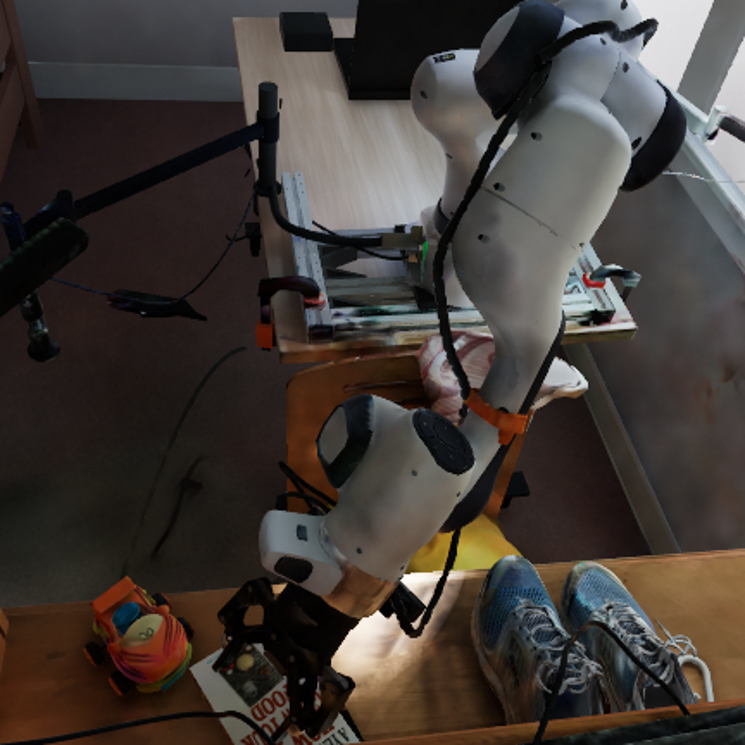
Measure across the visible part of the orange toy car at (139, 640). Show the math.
Actual span ≈ 12.5 cm
Endpoints: (100, 595), (175, 682)
Apparent span = √((175 − 100)² + (682 − 595)²) = 115 px
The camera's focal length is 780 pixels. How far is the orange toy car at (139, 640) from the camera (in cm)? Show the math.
Distance = focal length × actual span ÷ apparent span = 780 × 12.5 ÷ 115 = 84.8 cm
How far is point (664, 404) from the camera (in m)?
1.83
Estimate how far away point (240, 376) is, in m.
2.15
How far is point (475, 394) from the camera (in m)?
0.78
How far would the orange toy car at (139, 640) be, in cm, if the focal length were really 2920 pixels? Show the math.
Distance = focal length × actual span ÷ apparent span = 2920 × 12.5 ÷ 115 = 317.4 cm
